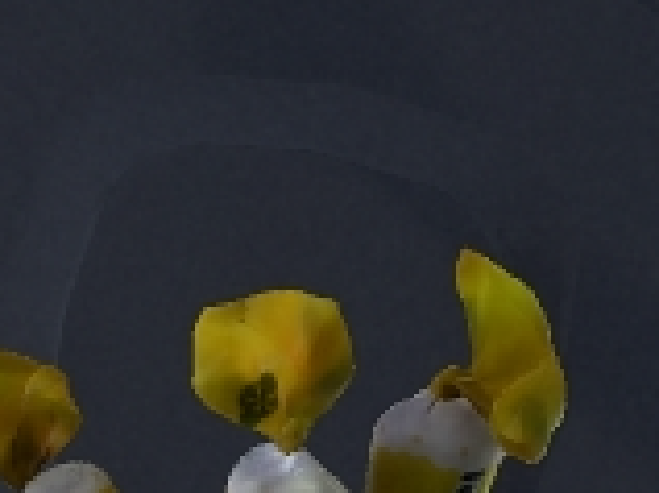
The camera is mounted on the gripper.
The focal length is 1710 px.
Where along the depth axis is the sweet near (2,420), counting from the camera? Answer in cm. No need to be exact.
20 cm.
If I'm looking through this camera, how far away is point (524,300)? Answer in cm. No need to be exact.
19 cm.
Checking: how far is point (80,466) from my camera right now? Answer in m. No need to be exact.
0.20 m.
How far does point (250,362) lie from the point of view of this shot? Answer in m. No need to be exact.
0.18 m.
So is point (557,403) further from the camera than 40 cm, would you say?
Nope.
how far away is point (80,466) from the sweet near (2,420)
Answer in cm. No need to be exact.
1 cm.
